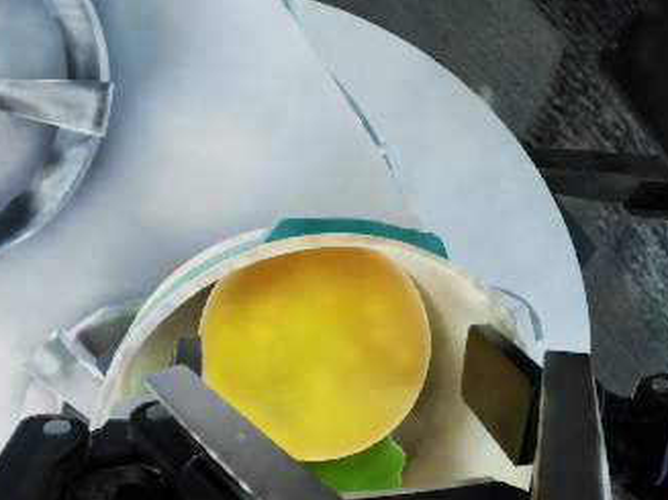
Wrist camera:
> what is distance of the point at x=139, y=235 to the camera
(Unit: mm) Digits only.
231
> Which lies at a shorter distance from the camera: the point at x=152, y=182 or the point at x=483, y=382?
point at x=483, y=382
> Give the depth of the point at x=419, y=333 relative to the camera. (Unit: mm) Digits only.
169
